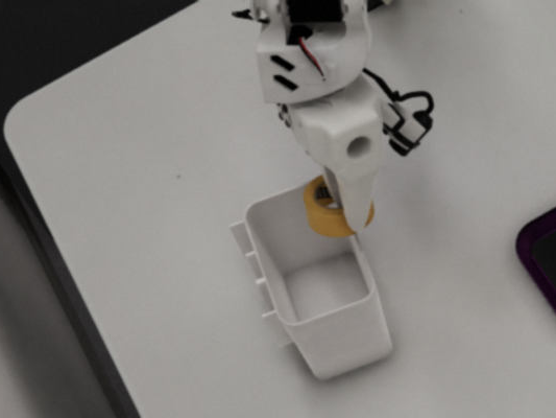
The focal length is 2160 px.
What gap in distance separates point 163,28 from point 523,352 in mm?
369

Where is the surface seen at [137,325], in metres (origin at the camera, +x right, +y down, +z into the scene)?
(-0.095, 0.079, 1.464)

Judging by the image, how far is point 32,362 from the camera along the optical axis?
65.15 inches

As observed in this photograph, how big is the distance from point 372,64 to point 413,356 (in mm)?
225

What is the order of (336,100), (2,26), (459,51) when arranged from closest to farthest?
(336,100), (459,51), (2,26)

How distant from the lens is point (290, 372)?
142.6 centimetres

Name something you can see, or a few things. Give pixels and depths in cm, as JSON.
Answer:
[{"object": "white container", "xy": [296, 273], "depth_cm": 145.5}]

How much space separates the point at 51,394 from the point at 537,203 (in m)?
0.44

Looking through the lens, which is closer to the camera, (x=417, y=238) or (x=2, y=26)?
(x=417, y=238)

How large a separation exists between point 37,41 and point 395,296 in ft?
2.18

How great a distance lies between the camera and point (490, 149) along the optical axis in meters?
1.47

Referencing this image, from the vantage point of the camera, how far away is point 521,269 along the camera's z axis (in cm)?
142.5

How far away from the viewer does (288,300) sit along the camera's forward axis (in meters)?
1.43

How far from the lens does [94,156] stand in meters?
1.53

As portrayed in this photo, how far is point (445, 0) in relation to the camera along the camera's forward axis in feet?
5.01

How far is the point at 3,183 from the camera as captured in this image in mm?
2293

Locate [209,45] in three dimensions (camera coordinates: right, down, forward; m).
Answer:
(-0.049, -0.117, 1.552)
